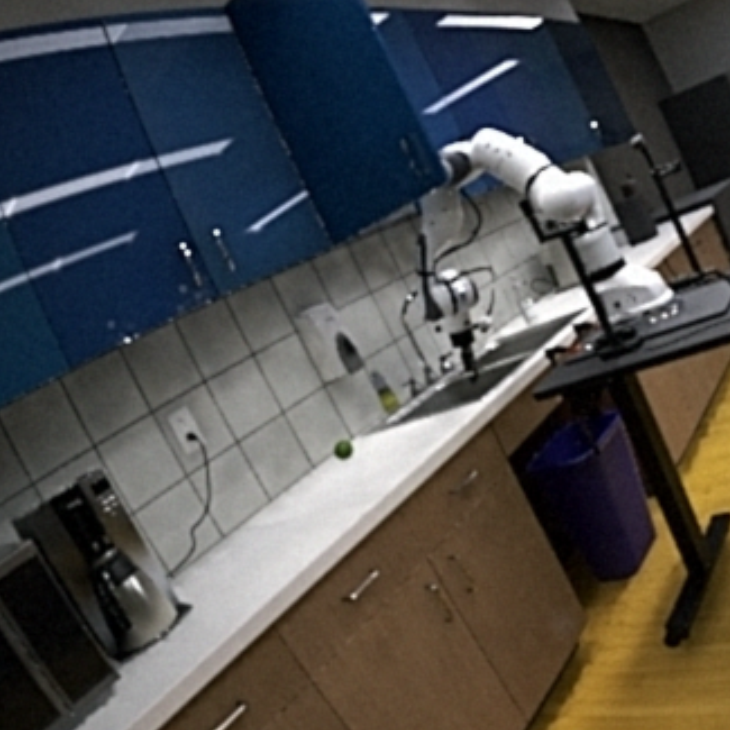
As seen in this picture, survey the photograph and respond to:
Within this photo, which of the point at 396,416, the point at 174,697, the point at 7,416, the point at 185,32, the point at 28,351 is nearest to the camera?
the point at 174,697

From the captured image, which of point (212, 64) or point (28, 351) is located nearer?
point (28, 351)

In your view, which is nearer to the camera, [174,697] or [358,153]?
[174,697]

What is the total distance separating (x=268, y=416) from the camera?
216.6 centimetres

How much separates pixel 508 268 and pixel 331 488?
1785 mm

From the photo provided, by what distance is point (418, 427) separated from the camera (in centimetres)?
202.5

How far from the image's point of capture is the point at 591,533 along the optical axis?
2.236m

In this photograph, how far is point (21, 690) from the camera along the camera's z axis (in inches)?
42.51

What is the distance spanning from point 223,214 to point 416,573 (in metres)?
1.012

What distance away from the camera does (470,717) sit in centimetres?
155.5

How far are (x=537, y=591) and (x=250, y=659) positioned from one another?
0.931 m

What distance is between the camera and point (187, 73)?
5.905 ft

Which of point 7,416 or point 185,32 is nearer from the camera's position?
point 7,416

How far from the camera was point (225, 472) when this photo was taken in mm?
2013

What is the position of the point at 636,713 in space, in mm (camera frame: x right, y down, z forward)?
(682, 930, 1601)

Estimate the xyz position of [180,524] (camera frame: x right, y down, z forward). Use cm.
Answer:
(-51.8, 42.7, 187.3)

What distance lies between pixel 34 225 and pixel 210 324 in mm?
755

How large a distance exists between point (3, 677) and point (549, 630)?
1.419 metres

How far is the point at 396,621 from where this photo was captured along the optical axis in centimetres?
150.7

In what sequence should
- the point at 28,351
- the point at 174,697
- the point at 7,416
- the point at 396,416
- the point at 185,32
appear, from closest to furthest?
the point at 174,697 < the point at 28,351 < the point at 7,416 < the point at 185,32 < the point at 396,416

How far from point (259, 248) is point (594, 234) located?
862 mm

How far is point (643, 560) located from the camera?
228.3cm

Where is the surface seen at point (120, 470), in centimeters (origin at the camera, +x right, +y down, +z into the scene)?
(-66.1, 27.0, 180.1)
